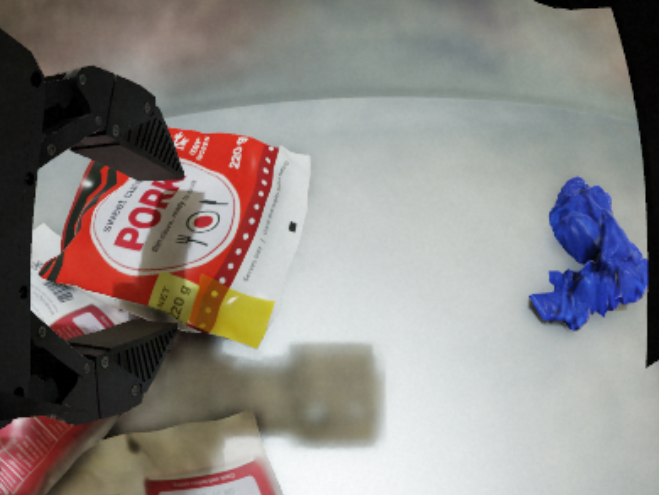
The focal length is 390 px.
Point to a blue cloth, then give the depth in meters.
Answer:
(575, 301), 0.209 meters

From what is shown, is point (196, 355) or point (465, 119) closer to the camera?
point (196, 355)

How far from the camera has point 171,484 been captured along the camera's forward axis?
0.491 feet

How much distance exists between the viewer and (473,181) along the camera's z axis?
0.874 feet

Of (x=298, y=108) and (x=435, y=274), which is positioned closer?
(x=435, y=274)

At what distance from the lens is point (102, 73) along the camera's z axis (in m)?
0.11

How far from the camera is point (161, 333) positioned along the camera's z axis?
0.17 m

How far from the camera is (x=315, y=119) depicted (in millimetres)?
292

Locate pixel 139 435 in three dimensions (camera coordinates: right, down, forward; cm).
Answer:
(-9.5, 9.3, 16.3)

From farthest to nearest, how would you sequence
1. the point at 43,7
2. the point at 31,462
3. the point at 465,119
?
the point at 465,119, the point at 43,7, the point at 31,462

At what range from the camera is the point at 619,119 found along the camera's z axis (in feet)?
1.08

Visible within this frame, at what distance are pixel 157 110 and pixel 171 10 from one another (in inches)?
4.90

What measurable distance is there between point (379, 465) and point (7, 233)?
0.582 ft

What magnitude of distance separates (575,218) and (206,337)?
0.799 feet

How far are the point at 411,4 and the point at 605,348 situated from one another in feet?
0.87

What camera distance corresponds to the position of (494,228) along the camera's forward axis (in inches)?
9.67

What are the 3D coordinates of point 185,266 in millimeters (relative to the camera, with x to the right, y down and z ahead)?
(-76, 9, 194)

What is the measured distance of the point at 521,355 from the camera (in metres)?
0.20

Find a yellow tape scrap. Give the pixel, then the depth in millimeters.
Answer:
(230,320), 201 millimeters
